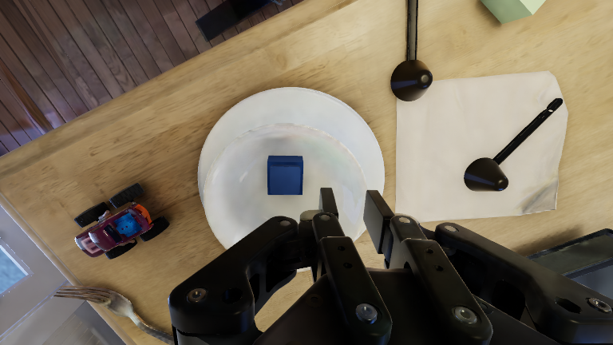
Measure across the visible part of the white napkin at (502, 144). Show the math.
Real size ≈ 16.7 cm
Endpoints: (396, 153), (564, 140)
Size in pixels = √((564 − 396)² + (153 − 140)²) = 169 px
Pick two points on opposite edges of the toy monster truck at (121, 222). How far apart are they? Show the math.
Real size ≈ 6.4 cm
Endpoints: (79, 247), (145, 209)
Size in pixels = √((145 − 79)² + (247 − 209)²) = 76 px
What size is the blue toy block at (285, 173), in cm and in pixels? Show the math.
Real size ≈ 3.6 cm
Endpoints: (285, 155), (285, 194)
Size in pixels = 194 − 155 = 39 px
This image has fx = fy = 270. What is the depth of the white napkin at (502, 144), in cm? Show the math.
Distance from the camera = focal length × real size / size in pixels = 270 × 16.7 / 169 = 26.7 cm
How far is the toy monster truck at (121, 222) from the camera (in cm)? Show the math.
Distance from the camera = focal length × real size / size in pixels = 270 × 6.4 / 76 = 22.7 cm
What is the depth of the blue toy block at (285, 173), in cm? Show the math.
Distance from the camera = focal length × real size / size in pixels = 270 × 3.6 / 39 = 24.9 cm
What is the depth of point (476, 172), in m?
0.264
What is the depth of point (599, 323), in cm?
7.4
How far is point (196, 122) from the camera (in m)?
0.251
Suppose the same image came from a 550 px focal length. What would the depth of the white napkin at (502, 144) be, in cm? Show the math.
Distance from the camera = focal length × real size / size in pixels = 550 × 16.7 / 169 = 54.3 cm
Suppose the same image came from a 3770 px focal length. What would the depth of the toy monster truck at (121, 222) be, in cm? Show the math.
Distance from the camera = focal length × real size / size in pixels = 3770 × 6.4 / 76 = 317.5 cm
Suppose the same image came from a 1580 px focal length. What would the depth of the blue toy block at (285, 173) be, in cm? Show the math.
Distance from the camera = focal length × real size / size in pixels = 1580 × 3.6 / 39 = 145.8 cm
